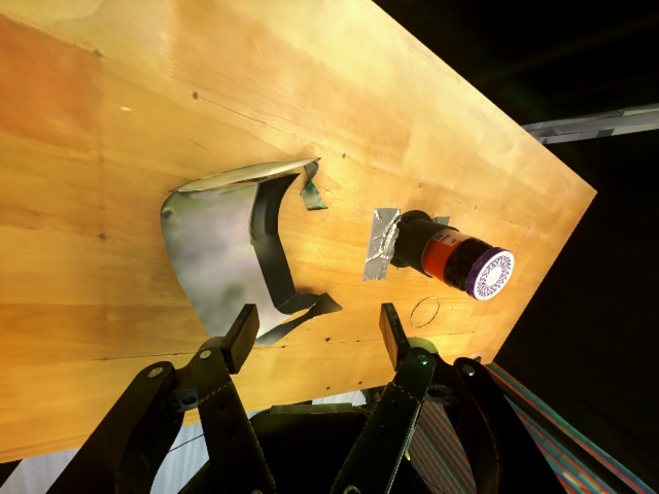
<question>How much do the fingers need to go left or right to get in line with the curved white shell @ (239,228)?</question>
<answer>About 7 centimeters left.</answer>
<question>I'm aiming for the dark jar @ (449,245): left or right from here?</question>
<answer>From what I can see, right.</answer>
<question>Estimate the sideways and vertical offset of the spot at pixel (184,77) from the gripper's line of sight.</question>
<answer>Approximately 12 centimeters left and 16 centimeters up.</answer>
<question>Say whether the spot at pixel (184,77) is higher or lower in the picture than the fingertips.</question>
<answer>In the picture, the spot at pixel (184,77) appears higher than the fingertips.</answer>
